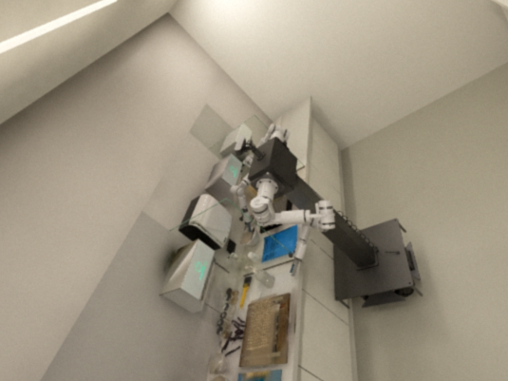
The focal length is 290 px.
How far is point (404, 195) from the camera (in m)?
2.745
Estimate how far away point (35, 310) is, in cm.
133.7
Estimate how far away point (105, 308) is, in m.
1.539
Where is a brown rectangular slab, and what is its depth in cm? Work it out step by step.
Pixel: (284, 338)
Edge pixels: (280, 363), (284, 293)
Apparent span = √((284 − 280)² + (363 − 293)²) = 70 px
Real span ≈ 37.0 cm
Depth = focal length × real span ÷ apparent span = 290 × 37.0 ÷ 70 = 153.3 cm
